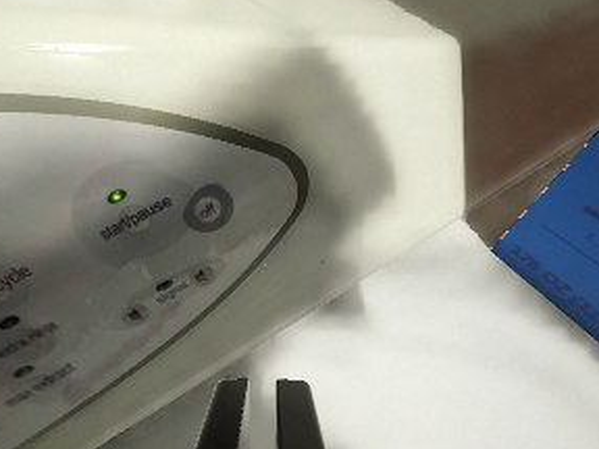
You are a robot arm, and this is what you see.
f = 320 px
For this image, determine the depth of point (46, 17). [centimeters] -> 7.4 centimeters
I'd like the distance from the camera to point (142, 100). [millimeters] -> 89 millimeters
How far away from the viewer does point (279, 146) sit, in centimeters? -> 11.5 centimeters
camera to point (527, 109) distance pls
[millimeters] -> 165 millimeters
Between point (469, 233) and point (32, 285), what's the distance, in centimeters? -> 19.3 centimeters
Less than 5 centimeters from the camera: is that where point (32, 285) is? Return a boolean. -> False
